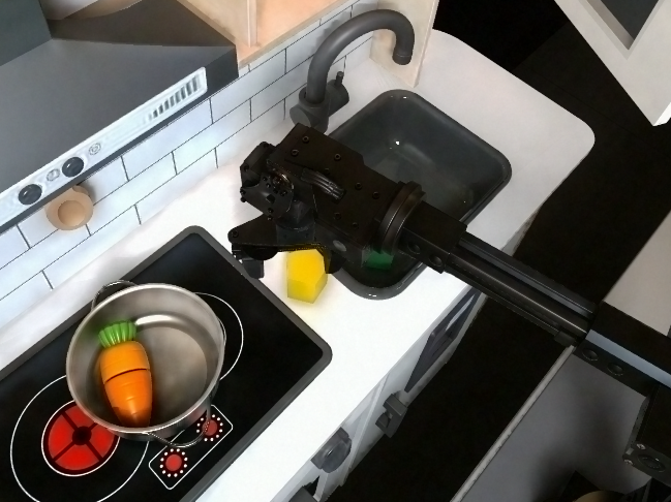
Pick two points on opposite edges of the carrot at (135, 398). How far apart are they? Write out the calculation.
Physical span ≈ 3.3 cm
Edges: (108, 398), (151, 398)
Span in the image = 151 − 108 = 43 px
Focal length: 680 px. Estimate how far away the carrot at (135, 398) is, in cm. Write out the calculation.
Distance = focal length × physical span / span in the image = 680 × 3.3 / 43 = 52.2 cm
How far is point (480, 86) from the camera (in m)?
0.82
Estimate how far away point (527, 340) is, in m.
1.23
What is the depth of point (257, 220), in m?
0.53
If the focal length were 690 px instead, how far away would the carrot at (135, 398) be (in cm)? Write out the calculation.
Distance = focal length × physical span / span in the image = 690 × 3.3 / 43 = 53.0 cm
